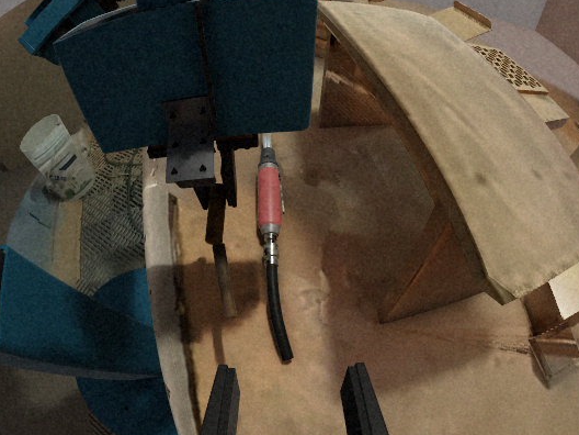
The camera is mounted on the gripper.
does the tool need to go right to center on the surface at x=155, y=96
No.
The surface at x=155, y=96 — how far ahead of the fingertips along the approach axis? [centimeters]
8.0 cm.
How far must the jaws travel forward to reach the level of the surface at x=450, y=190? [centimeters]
5.2 cm.
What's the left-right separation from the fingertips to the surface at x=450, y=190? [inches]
3.3 in right.
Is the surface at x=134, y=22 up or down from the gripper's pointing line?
Up.
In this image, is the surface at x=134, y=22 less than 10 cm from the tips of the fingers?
No.
